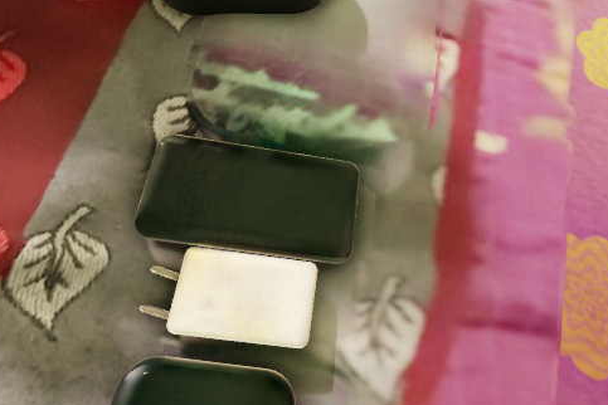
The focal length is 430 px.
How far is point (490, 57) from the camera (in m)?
0.35
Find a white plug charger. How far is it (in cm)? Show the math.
Pixel: (273, 296)
Endpoints: (176, 289), (313, 306)
Apparent span = sqrt((313 - 176)^2 + (306 - 289)^2) = 138 px
Actual span: about 7.3 cm
Depth = focal length * actual span / apparent span = 430 * 7.3 / 138 = 22.7 cm
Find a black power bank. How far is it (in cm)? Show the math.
Pixel: (267, 203)
Endpoints: (144, 184), (355, 212)
Apparent span = sqrt((355 - 144)^2 + (212 - 184)^2) = 213 px
Actual span: about 12.6 cm
Depth = focal length * actual span / apparent span = 430 * 12.6 / 213 = 25.4 cm
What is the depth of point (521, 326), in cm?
27.1
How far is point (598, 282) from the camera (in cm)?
29.0
